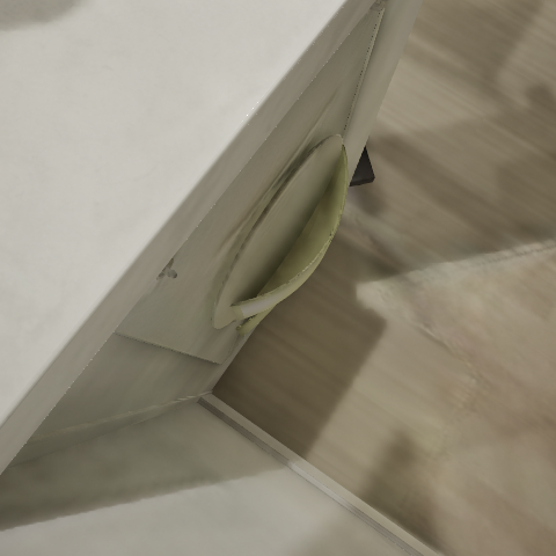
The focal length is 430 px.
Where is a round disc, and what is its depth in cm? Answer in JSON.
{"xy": [246, 271], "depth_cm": 48.5}
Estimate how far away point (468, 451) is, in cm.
110.4
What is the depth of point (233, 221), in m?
0.379
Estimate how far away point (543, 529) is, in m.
1.075
